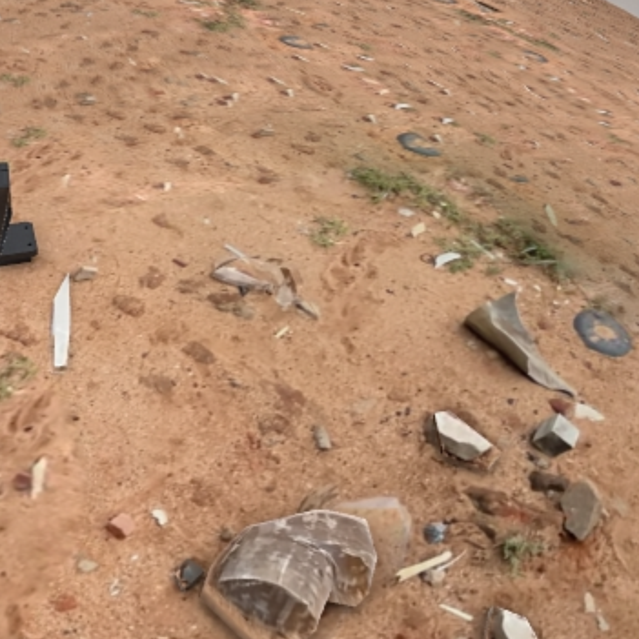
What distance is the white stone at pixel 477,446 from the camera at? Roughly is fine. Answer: 29 inches
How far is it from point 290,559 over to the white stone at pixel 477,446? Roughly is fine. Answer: 11 inches
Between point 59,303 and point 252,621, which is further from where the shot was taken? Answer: point 59,303
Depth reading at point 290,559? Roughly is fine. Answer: 21 inches
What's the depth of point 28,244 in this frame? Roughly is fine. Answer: 33 inches
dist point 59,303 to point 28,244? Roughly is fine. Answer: 4 inches
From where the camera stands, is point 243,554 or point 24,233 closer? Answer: point 243,554
